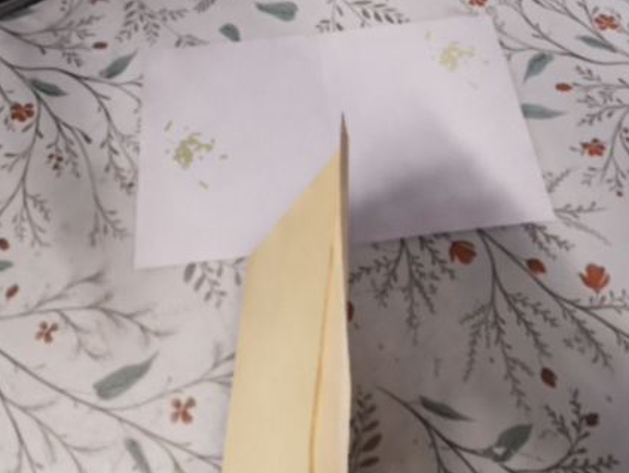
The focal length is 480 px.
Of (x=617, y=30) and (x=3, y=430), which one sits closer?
(x=3, y=430)

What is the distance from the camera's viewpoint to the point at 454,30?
33.1 centimetres

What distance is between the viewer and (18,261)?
283mm

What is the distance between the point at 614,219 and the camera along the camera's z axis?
267mm

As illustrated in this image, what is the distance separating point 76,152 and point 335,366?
244mm

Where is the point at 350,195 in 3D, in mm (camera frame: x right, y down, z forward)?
(22, -24, 284)

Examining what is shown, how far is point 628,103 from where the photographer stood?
0.989ft

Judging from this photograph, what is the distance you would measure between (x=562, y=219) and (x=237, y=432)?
0.212 m

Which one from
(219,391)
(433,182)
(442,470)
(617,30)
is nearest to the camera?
(442,470)

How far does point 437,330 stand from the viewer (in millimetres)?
248

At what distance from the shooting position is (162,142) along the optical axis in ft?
1.014

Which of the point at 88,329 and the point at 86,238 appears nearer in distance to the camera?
the point at 88,329

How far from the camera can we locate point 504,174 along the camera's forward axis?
28.1cm

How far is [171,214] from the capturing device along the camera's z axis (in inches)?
11.26

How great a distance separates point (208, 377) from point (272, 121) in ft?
0.527

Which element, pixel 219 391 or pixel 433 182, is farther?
pixel 433 182

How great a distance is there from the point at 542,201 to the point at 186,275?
0.209 meters

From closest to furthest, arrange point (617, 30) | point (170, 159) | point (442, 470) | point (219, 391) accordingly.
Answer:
point (442, 470)
point (219, 391)
point (170, 159)
point (617, 30)

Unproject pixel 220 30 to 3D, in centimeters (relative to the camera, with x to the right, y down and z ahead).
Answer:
(-6.4, -14.3, 34.9)

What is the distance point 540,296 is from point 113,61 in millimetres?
312

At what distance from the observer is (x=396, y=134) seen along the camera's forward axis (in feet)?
0.980

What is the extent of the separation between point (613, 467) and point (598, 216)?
13.7 cm

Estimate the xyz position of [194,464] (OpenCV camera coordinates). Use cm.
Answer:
(-5.7, 11.0, 22.9)
